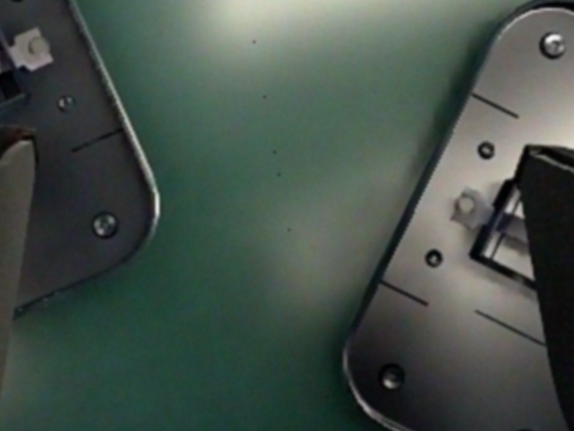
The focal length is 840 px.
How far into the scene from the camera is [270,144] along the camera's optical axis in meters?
0.127

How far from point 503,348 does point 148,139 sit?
6.1cm

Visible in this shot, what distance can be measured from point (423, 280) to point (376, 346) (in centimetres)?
1.2

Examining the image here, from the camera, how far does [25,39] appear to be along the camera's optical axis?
119mm

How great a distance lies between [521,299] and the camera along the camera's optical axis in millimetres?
129

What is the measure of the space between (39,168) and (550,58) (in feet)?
0.254

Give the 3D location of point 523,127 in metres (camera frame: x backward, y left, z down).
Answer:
(-0.130, -0.035, -0.013)

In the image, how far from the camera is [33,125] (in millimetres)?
120

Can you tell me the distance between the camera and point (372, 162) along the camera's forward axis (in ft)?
0.423

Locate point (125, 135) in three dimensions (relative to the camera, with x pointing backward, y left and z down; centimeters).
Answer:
(-12.2, 2.4, -1.2)

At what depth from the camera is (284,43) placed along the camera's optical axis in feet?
0.420

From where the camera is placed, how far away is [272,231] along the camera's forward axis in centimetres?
12.6

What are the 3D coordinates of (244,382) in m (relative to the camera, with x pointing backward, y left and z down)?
(-0.125, 0.006, 0.025)

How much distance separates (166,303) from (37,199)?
2.4cm

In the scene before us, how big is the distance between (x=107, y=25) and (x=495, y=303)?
7.1 cm

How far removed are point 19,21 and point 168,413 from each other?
62 millimetres

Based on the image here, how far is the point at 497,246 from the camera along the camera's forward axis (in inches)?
5.05

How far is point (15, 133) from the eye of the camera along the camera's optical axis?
3.87 inches
